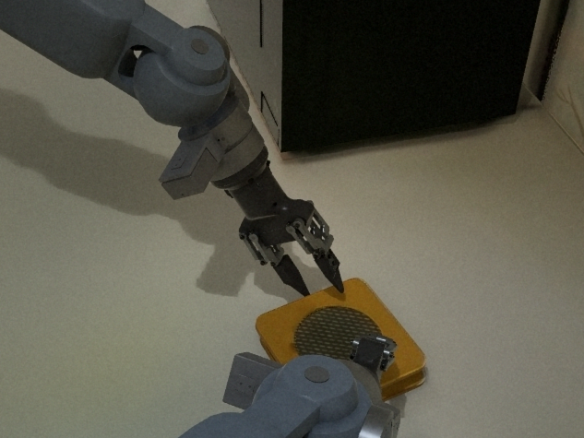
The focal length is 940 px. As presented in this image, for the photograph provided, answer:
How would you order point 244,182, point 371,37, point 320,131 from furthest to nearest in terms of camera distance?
1. point 320,131
2. point 371,37
3. point 244,182

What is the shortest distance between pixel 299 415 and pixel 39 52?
1.585 ft

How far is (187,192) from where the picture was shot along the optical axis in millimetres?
921

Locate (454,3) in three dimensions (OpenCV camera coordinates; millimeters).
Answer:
(210, -279, 1216)

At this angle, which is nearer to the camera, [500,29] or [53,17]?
[53,17]

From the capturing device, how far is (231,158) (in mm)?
953

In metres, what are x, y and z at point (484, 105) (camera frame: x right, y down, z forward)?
(0.277, -0.163, 1.351)

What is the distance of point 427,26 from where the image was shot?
48.37 inches

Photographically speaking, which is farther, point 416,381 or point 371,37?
point 371,37

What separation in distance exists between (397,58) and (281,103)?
0.165 metres

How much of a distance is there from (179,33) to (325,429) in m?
0.433

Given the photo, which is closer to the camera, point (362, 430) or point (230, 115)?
point (362, 430)

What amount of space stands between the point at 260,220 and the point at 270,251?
0.049 metres

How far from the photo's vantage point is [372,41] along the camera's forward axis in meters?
1.221

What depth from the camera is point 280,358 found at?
1023 mm

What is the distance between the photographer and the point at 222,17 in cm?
150.3

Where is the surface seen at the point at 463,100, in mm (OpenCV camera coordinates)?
(243, -167, 1334)

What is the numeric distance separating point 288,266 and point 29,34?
37.9 centimetres

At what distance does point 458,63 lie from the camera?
128.5 cm

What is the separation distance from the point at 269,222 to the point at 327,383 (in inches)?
14.28

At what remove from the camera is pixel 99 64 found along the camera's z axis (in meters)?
0.923

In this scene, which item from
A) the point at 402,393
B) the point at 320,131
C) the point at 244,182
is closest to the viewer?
the point at 244,182

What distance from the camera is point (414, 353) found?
1.034 metres
